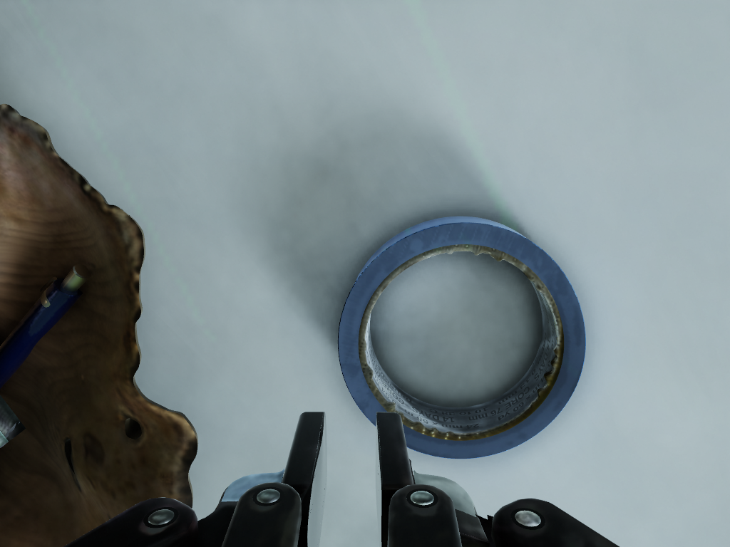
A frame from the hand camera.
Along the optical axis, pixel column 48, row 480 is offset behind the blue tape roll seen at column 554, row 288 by 3.8 cm.
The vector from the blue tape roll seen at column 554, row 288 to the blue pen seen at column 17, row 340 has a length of 21.1 cm.
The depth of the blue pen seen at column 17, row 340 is 21.0 cm.
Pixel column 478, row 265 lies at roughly 22.2 cm from the camera.
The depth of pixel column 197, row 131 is 22.1 cm.
